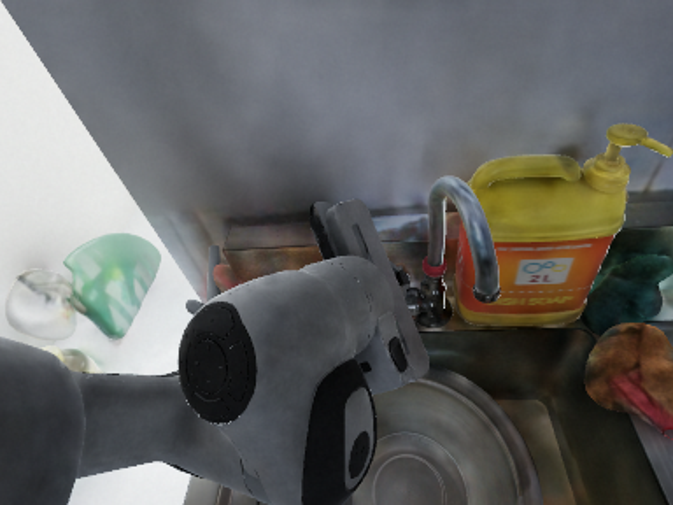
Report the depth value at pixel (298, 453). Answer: around 10.0 inches
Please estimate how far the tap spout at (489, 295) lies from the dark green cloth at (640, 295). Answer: around 12.0 inches
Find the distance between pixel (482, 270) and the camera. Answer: around 12.2 inches
